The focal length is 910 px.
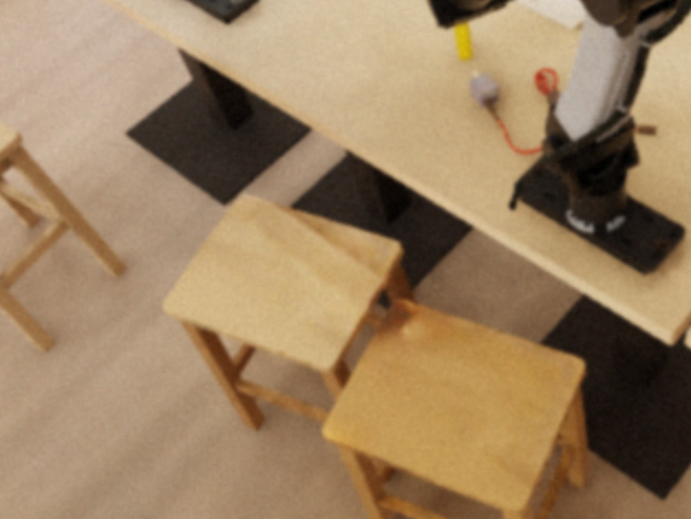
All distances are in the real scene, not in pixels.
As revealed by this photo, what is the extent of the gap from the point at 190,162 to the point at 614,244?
1472 mm

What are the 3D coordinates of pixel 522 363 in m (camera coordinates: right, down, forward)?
(0.254, 0.149, 1.278)

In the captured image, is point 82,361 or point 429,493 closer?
point 429,493

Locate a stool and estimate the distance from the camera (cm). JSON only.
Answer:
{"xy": [277, 270], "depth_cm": 147.5}

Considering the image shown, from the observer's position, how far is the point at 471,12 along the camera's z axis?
107.0cm

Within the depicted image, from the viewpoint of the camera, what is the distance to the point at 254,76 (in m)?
1.287

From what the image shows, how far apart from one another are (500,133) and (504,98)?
6.1cm

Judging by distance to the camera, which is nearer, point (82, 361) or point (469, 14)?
point (469, 14)

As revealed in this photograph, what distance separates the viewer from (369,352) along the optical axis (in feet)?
4.422

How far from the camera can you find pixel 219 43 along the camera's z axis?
52.83 inches

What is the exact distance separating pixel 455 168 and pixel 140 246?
121.5 cm

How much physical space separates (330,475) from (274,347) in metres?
0.442

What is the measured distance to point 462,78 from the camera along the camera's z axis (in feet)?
3.943

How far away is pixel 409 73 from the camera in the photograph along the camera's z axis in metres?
1.227

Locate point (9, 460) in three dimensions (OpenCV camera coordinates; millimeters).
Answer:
(-665, 408, 1911)

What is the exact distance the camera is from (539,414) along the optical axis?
1.226 m

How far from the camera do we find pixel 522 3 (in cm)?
125.9

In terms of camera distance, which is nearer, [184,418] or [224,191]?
[184,418]
